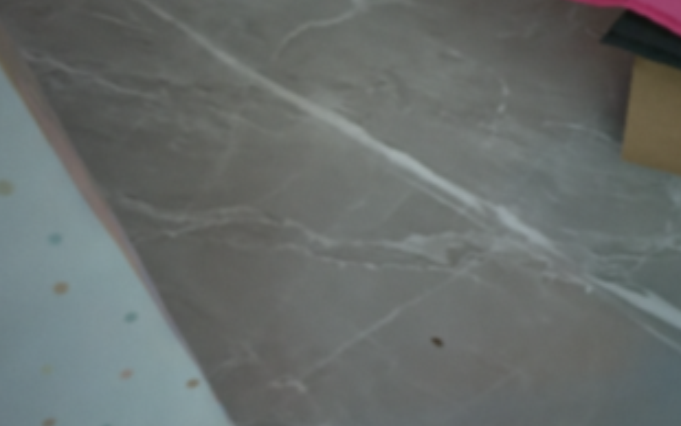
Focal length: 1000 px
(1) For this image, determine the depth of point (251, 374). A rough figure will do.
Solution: roughly 26cm
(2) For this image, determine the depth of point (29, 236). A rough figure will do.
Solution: roughly 13cm
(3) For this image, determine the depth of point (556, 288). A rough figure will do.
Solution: roughly 26cm
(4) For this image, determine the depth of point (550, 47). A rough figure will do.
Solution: roughly 32cm
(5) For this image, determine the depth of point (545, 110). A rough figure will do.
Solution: roughly 30cm
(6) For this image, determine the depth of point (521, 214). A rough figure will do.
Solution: roughly 28cm
